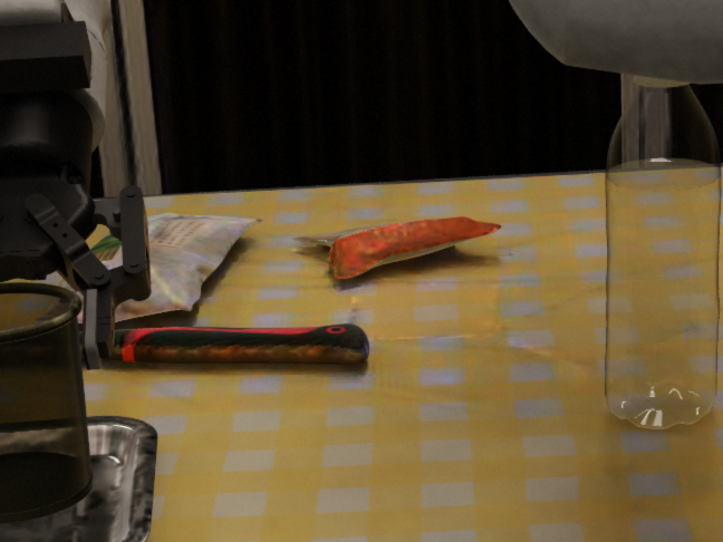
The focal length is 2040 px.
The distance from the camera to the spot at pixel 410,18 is 187.9cm.
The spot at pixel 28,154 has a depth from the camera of 108.3cm.
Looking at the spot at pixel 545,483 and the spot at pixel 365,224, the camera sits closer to the spot at pixel 545,483.
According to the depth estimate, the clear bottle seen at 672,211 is 105.5cm from the camera.
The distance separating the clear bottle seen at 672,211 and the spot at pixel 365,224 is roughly 47.1cm.
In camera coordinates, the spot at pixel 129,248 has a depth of 106.4cm.
